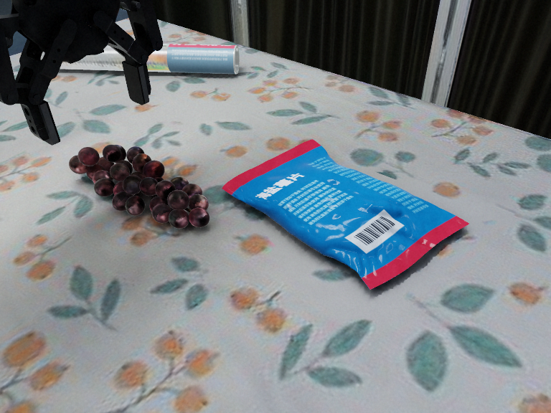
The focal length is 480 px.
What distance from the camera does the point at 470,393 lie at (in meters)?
0.307

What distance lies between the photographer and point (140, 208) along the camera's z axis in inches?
17.45

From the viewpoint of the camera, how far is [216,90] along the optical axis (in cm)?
65.7

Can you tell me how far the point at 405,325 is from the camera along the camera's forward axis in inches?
13.75

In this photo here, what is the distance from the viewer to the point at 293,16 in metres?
1.209

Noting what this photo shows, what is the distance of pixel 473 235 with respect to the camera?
422 millimetres

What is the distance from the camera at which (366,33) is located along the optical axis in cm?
110.4

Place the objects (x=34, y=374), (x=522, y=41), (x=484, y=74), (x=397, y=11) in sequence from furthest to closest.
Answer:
(x=397, y=11) → (x=484, y=74) → (x=522, y=41) → (x=34, y=374)

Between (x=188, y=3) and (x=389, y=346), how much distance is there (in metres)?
1.157

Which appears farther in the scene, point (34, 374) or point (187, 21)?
point (187, 21)

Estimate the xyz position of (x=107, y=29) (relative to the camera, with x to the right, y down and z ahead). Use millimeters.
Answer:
(-133, -140, 379)

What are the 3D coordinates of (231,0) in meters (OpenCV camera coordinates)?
(-0.116, -0.544, 1.269)

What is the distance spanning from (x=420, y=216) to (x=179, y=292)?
0.702ft

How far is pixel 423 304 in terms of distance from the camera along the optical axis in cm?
36.4

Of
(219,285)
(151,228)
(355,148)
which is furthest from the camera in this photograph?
(355,148)

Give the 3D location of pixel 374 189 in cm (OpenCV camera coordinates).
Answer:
(8.9, -1.5, 43.2)

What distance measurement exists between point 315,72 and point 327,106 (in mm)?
105

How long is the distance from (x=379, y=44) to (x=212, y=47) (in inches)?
21.81

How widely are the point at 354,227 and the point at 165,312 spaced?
0.164 m

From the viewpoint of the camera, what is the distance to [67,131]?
57.8 cm

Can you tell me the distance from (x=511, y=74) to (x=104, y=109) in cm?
75.7

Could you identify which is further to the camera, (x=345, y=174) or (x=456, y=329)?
(x=345, y=174)

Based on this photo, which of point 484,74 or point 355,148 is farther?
point 484,74
